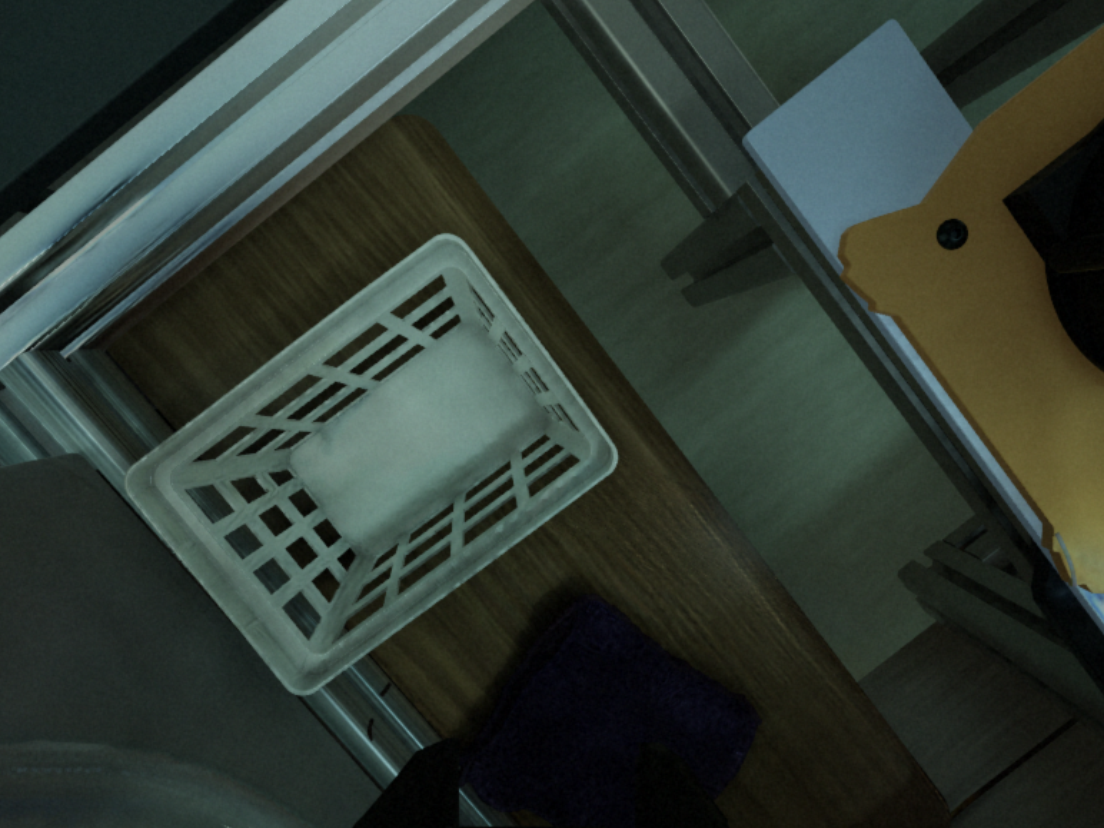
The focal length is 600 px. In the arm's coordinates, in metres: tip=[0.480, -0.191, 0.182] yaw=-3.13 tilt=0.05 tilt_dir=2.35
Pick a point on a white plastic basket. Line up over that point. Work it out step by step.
White plastic basket: pixel (391, 454)
Going straight down, the gripper lands at: (554, 571)
Gap right in the image ≈ -0.074 m
Gap up in the image ≈ 0.056 m
Image right, in the arm's axes = (cos(yaw), sin(yaw)) = (cos(-3.13), sin(-3.13)) = (-1.000, -0.012)
Image up, in the arm's axes = (-sin(yaw), cos(yaw)) = (0.012, -1.000)
Move = gap right × image right + gap up × image up = -0.074 × (-1.000, -0.012) + 0.056 × (0.012, -1.000) = (0.075, -0.055) m
Goal = tip + move = (0.480, -0.191) + (0.075, -0.055) = (0.555, -0.246) m
Length of the move = √(0.075² + (-0.055)²) = 0.093 m
Lined up to begin with (within 0.02 m)? 0.093 ≥ 0.02, so no
